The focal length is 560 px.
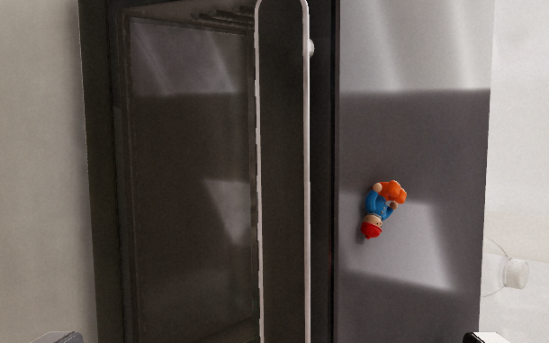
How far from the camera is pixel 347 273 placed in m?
0.286

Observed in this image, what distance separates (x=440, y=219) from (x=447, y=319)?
0.077m

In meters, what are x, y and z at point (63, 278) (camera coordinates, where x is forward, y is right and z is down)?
(0.388, -0.145, 0.074)

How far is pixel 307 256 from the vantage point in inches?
9.70

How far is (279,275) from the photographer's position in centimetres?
25.2

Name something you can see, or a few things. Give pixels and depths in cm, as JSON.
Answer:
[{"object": "small toy figurine", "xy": [371, 227], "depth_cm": 28.6}]

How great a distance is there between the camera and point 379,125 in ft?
0.977

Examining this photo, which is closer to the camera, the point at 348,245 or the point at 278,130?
the point at 278,130

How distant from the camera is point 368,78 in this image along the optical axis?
0.286 metres

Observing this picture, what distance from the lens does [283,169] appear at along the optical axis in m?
0.245

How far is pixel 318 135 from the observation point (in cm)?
27.5

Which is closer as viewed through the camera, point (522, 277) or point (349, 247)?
point (349, 247)

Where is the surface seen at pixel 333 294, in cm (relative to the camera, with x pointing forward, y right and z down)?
(28.1, 3.0, 6.3)

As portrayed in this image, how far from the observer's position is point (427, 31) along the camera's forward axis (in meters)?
0.331

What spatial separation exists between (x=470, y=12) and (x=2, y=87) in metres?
0.305

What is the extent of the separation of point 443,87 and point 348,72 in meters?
0.107

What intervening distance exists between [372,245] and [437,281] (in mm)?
95

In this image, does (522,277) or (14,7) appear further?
(522,277)
